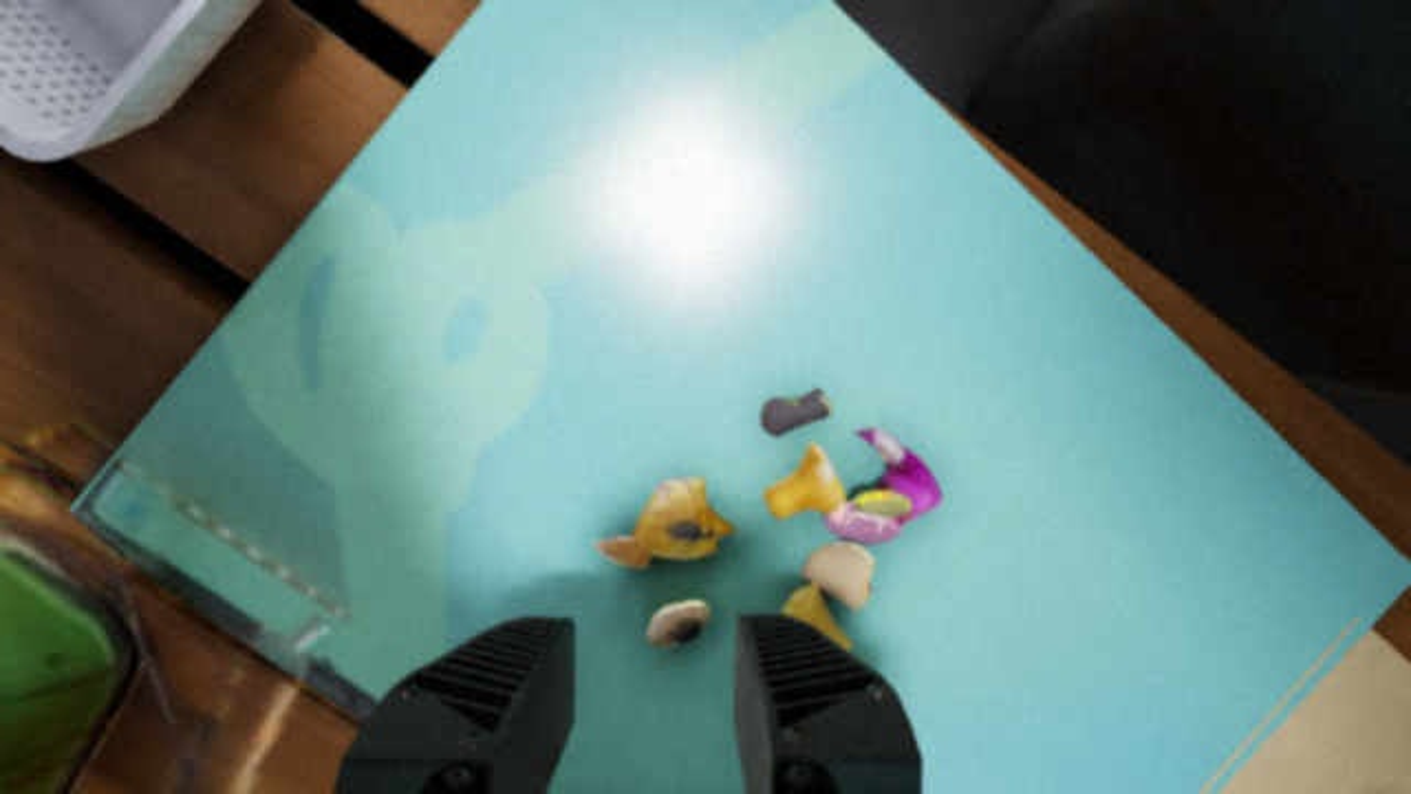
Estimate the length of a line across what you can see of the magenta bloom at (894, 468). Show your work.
Real size ≈ 2.5 cm
Opposite edges: (868, 428), (925, 513)
Size in the image = √((925 − 868)² + (513 − 428)²) = 102 px
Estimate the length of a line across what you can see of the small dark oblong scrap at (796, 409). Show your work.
Real size ≈ 1.8 cm
Opposite edges: (760, 424), (827, 397)
Size in the image = √((827 − 760)² + (424 − 397)²) = 72 px
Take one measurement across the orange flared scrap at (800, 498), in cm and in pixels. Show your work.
Real size ≈ 1.9 cm
Opposite edges: (779, 520), (833, 466)
Size in the image = √((833 − 779)² + (520 − 466)²) = 76 px
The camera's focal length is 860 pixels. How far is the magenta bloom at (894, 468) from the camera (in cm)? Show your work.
Depth = focal length × real size ÷ size in the image = 860 × 2.5 ÷ 102 = 21.1 cm
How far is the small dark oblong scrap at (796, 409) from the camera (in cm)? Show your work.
Depth = focal length × real size ÷ size in the image = 860 × 1.8 ÷ 72 = 21.5 cm
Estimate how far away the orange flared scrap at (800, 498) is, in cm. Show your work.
Depth = focal length × real size ÷ size in the image = 860 × 1.9 ÷ 76 = 21.5 cm
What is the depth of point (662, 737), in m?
0.235
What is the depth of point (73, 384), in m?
0.226
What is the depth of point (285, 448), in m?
0.224
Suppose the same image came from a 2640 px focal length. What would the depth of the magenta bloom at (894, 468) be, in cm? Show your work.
Depth = focal length × real size ÷ size in the image = 2640 × 2.5 ÷ 102 = 64.7 cm
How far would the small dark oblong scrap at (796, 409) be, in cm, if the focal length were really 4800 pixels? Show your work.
Depth = focal length × real size ÷ size in the image = 4800 × 1.8 ÷ 72 = 120.0 cm
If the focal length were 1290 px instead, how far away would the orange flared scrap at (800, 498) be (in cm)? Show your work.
Depth = focal length × real size ÷ size in the image = 1290 × 1.9 ÷ 76 = 32.2 cm
